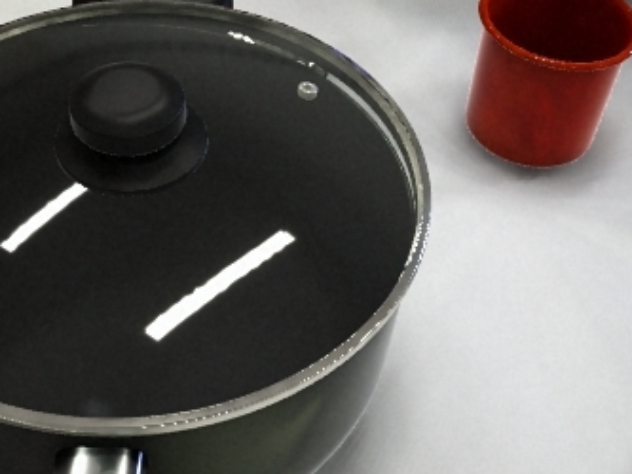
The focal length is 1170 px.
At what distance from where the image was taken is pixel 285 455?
0.462 meters

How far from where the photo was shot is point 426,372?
0.578 metres

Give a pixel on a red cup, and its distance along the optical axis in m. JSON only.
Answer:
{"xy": [576, 52], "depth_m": 0.711}

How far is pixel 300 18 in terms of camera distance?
2.541 feet

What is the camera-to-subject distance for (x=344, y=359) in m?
0.435

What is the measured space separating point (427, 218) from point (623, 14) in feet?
0.845

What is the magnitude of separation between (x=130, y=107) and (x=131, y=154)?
0.059ft

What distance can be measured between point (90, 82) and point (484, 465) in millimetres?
250

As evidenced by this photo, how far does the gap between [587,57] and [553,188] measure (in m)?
0.088

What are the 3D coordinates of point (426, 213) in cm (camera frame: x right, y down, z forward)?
(4.5, -1.0, 48.3)

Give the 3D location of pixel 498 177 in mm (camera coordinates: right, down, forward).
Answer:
(106, -35, 683)

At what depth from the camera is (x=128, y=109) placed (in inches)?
17.61

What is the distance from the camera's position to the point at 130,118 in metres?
0.445

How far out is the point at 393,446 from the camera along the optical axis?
545 millimetres

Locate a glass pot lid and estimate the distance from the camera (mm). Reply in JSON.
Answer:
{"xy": [188, 217], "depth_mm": 452}

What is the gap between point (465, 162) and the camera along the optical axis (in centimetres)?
69.0
